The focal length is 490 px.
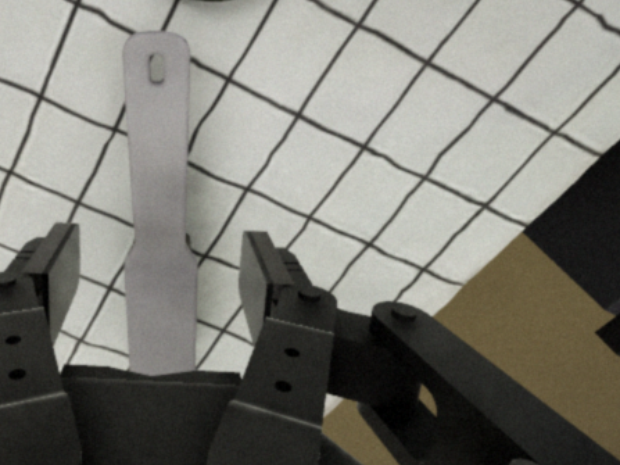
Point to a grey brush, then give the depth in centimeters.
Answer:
(162, 239), 22.0 centimeters

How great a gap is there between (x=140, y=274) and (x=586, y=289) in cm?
27.7

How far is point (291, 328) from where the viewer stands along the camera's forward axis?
94mm

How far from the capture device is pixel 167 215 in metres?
0.209

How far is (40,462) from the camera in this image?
5.2cm

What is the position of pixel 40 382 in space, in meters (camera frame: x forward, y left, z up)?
(0.066, 0.039, -0.022)

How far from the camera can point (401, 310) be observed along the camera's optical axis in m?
0.115

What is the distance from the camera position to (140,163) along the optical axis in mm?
190

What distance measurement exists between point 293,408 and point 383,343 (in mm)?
41

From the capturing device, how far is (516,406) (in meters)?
0.095

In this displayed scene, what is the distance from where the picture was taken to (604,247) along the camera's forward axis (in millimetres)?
375

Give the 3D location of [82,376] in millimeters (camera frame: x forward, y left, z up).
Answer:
(80, 39, -25)

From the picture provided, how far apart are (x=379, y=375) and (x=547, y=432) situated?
32 millimetres

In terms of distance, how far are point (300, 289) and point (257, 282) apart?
0.020 m

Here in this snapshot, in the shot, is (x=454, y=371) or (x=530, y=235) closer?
(x=454, y=371)

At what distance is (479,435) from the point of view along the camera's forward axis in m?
0.093
